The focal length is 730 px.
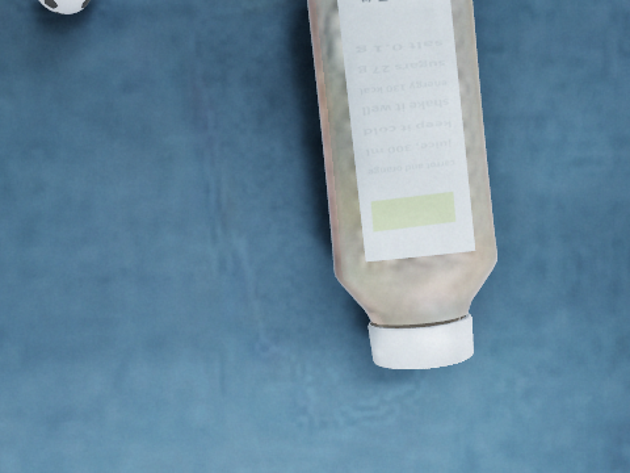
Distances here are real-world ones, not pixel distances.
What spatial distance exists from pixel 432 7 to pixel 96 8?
14.2 centimetres

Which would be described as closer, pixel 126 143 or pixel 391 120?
pixel 391 120

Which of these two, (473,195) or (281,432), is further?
(281,432)

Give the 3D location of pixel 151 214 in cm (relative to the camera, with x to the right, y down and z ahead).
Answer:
(-7.0, -0.9, 31.3)

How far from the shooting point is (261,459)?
317 millimetres

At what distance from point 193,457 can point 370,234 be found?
0.130 metres

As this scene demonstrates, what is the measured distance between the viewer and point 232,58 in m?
0.309

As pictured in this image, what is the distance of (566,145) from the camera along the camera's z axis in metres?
0.306

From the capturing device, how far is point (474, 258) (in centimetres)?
27.0

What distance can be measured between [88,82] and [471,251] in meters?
0.175

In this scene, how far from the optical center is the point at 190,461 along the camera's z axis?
0.318m

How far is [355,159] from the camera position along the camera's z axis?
0.883 feet

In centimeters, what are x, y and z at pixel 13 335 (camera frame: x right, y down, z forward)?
(-12.9, 4.2, 31.8)

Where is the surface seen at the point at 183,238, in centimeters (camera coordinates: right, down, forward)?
(-5.6, 0.1, 31.3)

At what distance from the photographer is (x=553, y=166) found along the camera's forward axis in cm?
30.6

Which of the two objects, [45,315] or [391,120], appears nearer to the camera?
[391,120]

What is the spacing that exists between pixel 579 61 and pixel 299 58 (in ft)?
0.389

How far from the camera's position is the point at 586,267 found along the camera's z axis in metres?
0.308

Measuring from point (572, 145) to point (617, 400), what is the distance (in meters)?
0.112

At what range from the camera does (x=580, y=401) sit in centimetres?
31.1

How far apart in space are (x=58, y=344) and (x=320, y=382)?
11.4 cm
